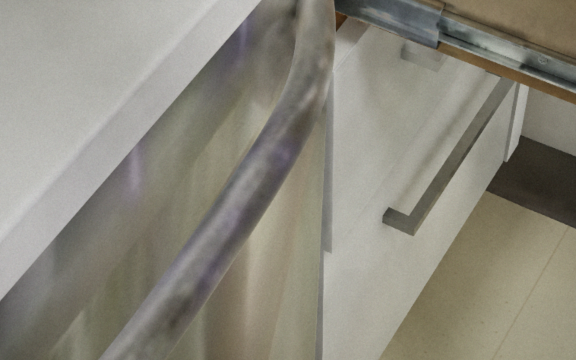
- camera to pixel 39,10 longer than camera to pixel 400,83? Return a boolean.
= false
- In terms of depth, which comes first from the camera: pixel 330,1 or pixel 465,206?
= pixel 330,1
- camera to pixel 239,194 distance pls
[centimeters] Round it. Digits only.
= 70
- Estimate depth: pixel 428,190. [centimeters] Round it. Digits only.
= 124
